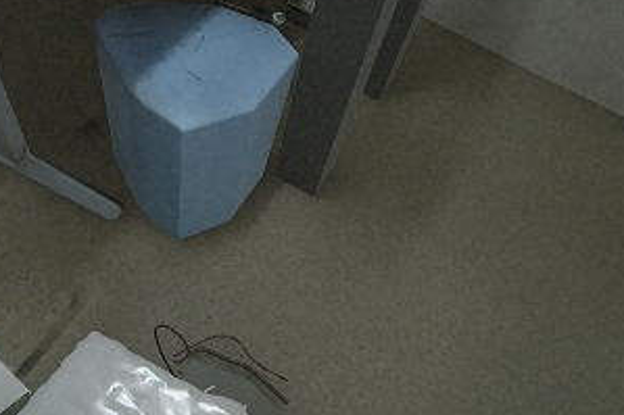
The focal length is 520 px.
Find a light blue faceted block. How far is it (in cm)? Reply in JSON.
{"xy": [201, 84], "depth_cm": 113.3}
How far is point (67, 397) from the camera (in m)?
0.927
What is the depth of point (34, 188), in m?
1.462
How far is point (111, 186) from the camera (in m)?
1.502
